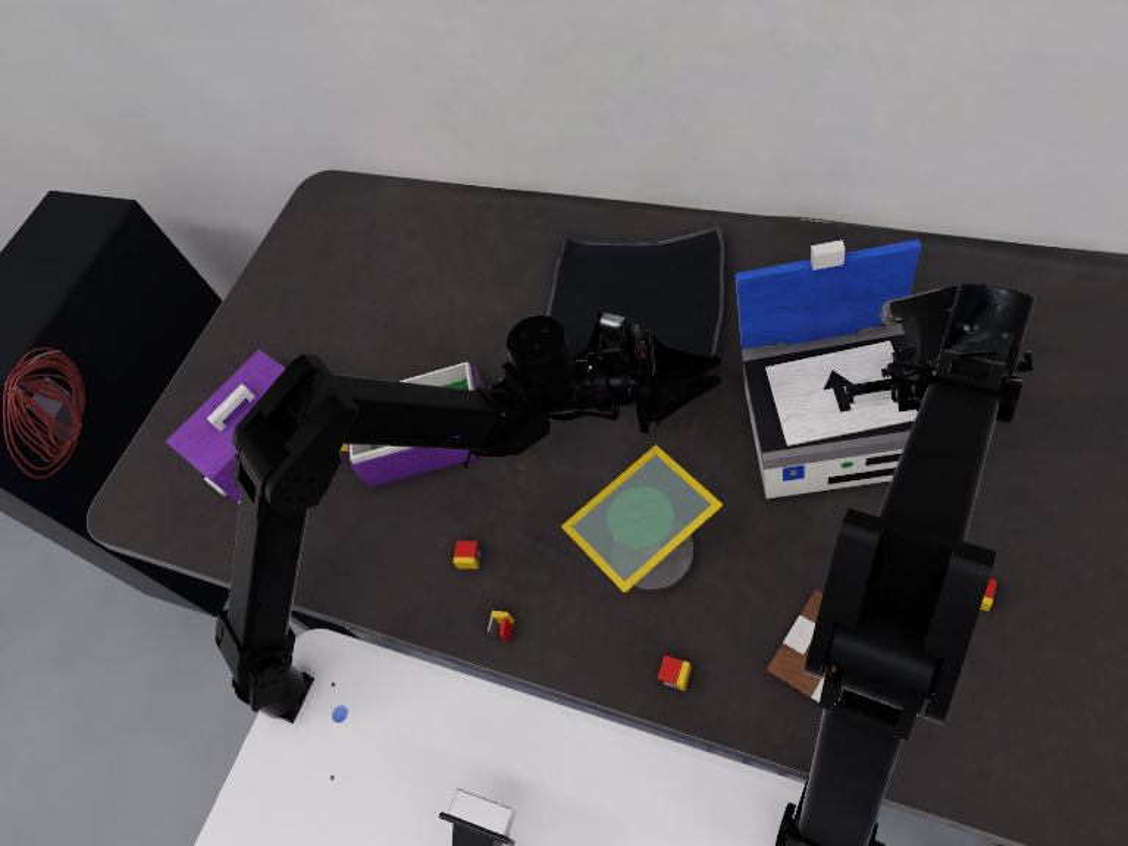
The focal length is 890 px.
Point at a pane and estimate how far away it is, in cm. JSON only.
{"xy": [610, 532], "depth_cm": 94.5}
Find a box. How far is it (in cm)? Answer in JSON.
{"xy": [824, 317], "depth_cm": 97.4}
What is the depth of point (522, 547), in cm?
107.6
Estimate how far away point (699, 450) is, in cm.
109.0
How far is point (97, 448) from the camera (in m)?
1.613
